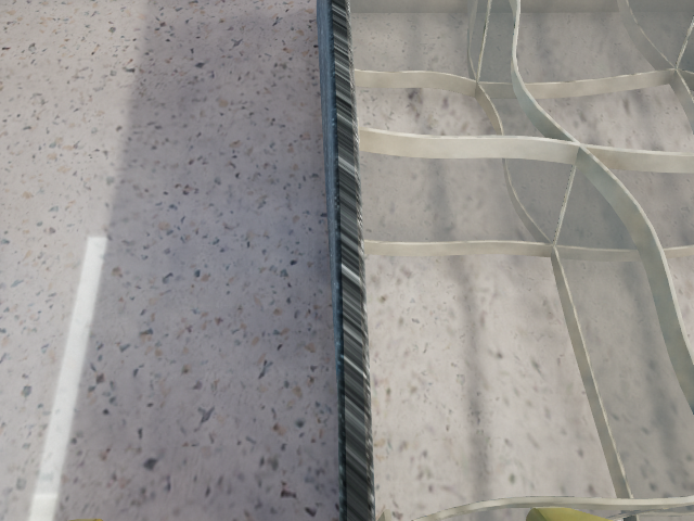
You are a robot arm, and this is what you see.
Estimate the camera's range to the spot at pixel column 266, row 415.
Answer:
I'd say 19.4 centimeters.
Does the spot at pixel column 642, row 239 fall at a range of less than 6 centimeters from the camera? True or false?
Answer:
false
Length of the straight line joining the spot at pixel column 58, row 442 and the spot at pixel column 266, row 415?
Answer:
Approximately 6.6 centimeters.
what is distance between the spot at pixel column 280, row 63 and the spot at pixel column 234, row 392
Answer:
I'd say 15.5 centimeters.
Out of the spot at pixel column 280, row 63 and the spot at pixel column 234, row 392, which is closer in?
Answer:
The spot at pixel column 234, row 392 is nearer the lens.
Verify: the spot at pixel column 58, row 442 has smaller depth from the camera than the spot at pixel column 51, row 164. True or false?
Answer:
true
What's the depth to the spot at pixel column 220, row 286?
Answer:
Close to 21.7 centimeters.
